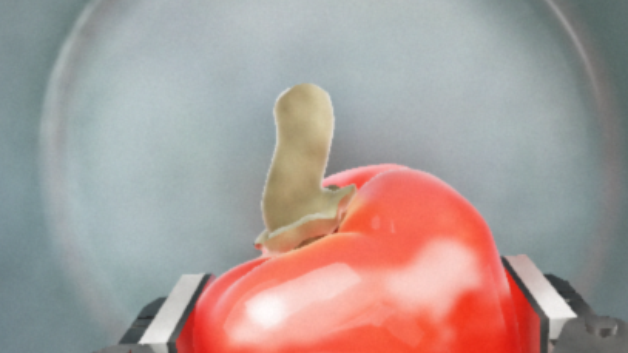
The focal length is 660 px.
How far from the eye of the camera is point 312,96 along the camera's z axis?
127 millimetres

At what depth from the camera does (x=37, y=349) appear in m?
0.16

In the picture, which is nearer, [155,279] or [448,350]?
[448,350]

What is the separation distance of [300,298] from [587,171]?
0.339 feet

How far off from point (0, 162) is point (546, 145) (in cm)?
13.7

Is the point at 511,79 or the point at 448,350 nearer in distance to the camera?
the point at 448,350

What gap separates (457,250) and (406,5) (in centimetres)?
8.0

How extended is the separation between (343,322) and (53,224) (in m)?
0.10

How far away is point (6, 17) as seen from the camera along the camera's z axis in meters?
0.14

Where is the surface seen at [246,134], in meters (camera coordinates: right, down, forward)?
(-0.018, -0.011, 0.180)

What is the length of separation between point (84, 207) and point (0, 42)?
0.177 feet

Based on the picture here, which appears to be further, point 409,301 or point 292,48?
point 292,48

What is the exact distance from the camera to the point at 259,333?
0.375 ft

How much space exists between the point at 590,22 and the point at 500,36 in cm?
2.2

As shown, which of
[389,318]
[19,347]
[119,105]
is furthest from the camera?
[119,105]

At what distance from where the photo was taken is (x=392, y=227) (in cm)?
12.0

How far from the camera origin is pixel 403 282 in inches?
4.38

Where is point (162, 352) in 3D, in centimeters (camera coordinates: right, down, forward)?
(-2.7, 3.1, 11.7)

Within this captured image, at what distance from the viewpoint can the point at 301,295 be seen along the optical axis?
11.5 cm

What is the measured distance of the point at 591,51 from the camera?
0.17 meters

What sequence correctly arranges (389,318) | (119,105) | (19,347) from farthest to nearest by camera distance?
(119,105) → (19,347) → (389,318)

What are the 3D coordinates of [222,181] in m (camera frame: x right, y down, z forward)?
(-0.025, 0.001, 0.182)

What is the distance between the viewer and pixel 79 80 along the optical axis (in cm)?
17.7
